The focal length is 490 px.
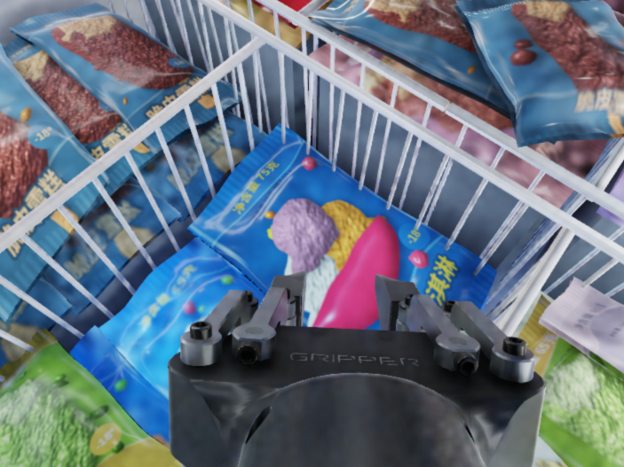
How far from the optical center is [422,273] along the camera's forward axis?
0.927ft

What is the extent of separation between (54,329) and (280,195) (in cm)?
15.9

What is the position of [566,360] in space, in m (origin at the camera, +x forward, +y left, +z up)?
(0.220, -0.116, -0.058)

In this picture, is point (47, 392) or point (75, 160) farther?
point (75, 160)

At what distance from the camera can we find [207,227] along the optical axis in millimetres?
307

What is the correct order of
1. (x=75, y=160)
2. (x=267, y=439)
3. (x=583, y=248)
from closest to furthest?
(x=267, y=439) → (x=583, y=248) → (x=75, y=160)

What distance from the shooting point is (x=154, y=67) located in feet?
1.11

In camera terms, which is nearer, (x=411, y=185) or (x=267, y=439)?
(x=267, y=439)

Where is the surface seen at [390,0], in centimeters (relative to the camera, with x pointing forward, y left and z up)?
(25.8, -4.2, 12.4)

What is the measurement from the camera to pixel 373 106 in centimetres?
25.0

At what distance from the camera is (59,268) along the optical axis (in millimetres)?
252

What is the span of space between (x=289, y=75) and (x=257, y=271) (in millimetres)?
147

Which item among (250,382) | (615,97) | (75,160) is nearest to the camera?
(250,382)

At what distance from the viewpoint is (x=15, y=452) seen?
0.23 meters

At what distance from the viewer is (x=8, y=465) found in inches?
8.88

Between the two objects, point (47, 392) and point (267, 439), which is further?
point (47, 392)

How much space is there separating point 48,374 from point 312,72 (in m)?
0.21

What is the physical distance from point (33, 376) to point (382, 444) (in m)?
0.24

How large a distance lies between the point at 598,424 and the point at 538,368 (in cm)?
3.3

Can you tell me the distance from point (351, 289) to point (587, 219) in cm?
15.2

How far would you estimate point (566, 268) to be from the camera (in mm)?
292

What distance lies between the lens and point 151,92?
1.069ft

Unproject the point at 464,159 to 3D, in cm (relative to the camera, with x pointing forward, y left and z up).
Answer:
(23.2, -7.3, 3.5)
